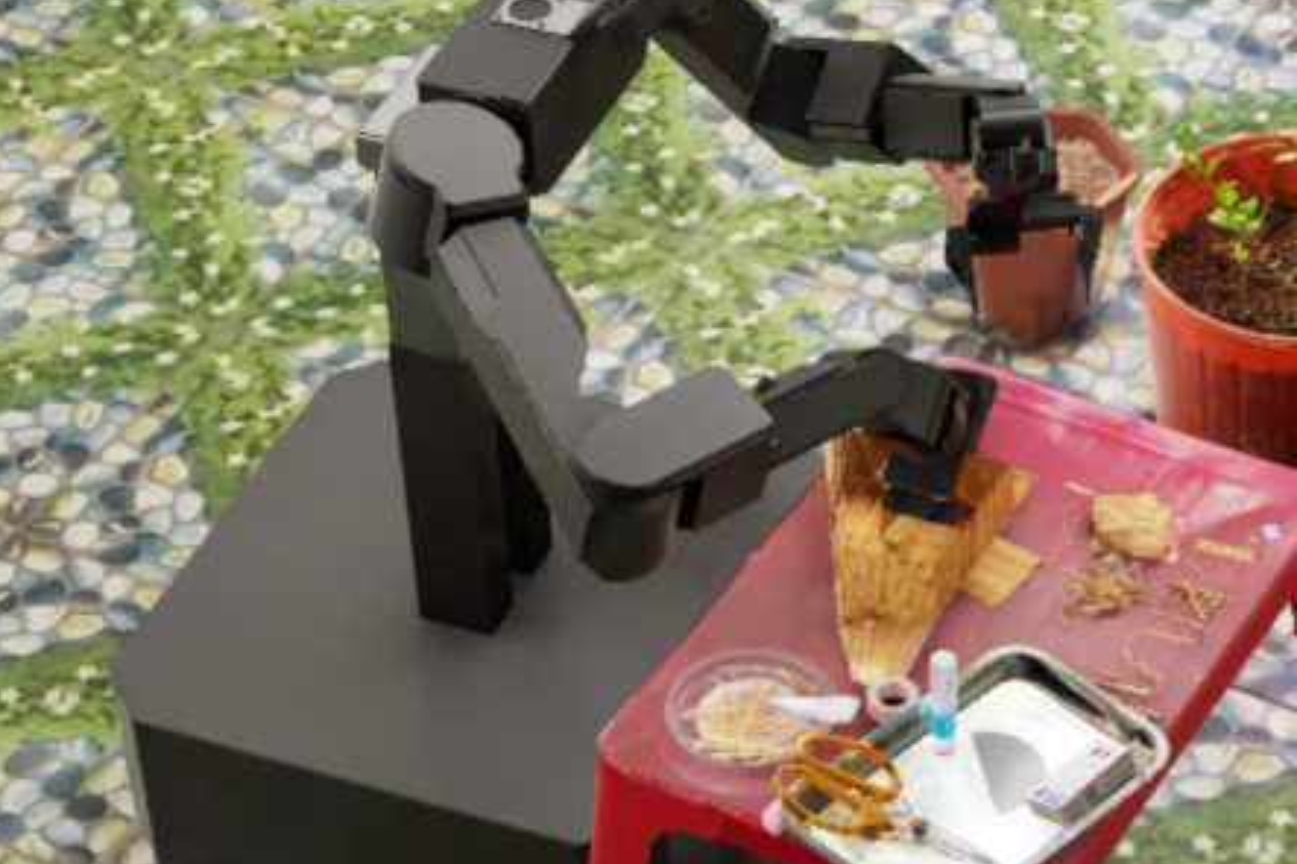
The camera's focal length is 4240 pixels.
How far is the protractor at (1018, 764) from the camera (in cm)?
375.3
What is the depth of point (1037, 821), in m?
3.594
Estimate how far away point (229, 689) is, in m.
4.165
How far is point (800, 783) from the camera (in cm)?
362.1
